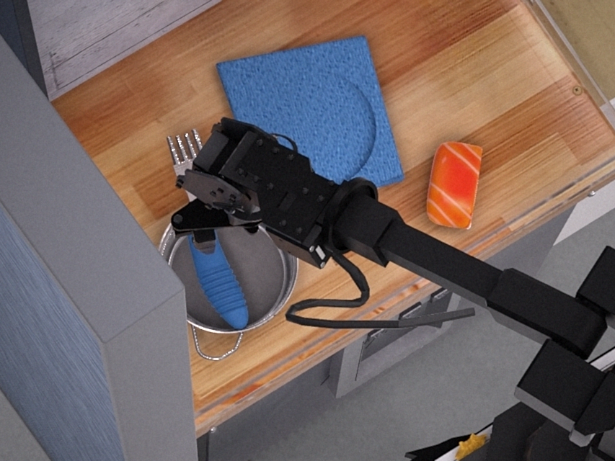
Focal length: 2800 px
1. how far away is the point at (506, 101) from the camera in this shot
(Unit: cm) Tell me briefly.
Depth: 204 cm.
2. how far away is the fork at (221, 294) from the camera in this shot
(Unit: cm) Tell me briefly.
Depth: 196 cm.
3. how far away is the point at (378, 67) from the camera in this shot
(Unit: cm) Tell me briefly.
Depth: 204 cm.
4. how far away is the point at (391, 396) from the camera in this shot
(Unit: cm) Tell me briefly.
Depth: 254 cm.
5. how far away is the point at (30, 29) from the camera in this shot
(Unit: cm) Tell me briefly.
Depth: 171 cm.
6. how far away is the point at (349, 451) from the camera in this shot
(Unit: cm) Tell me briefly.
Depth: 253 cm.
